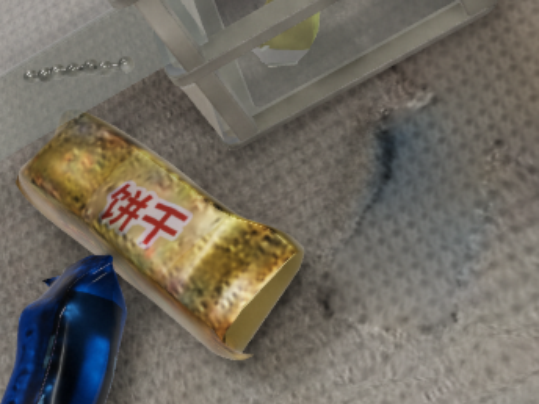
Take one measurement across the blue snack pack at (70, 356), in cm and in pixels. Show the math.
Physical span ~ 5.0 cm
Endpoints: (17, 344), (115, 367)
Span in the image = sqrt((115 - 17)**2 + (367 - 344)**2) = 101 px
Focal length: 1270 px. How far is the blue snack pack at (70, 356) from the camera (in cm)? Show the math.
Depth = focal length * physical span / span in the image = 1270 * 5.0 / 101 = 62.9 cm
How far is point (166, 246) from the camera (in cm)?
60.1
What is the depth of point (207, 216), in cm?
59.7
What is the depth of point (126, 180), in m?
0.64
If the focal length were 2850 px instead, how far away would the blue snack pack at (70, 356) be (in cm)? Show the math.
Depth = focal length * physical span / span in the image = 2850 * 5.0 / 101 = 141.1 cm
